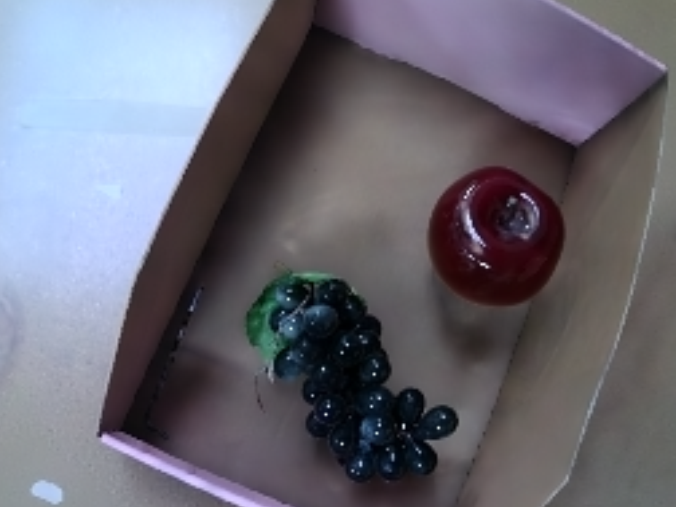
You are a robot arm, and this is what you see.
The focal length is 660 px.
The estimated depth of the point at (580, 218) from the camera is 15.5 inches.
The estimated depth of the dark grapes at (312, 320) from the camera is 12.8 inches.
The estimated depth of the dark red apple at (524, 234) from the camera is 13.2 inches.
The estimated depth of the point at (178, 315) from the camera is 14.8 inches.
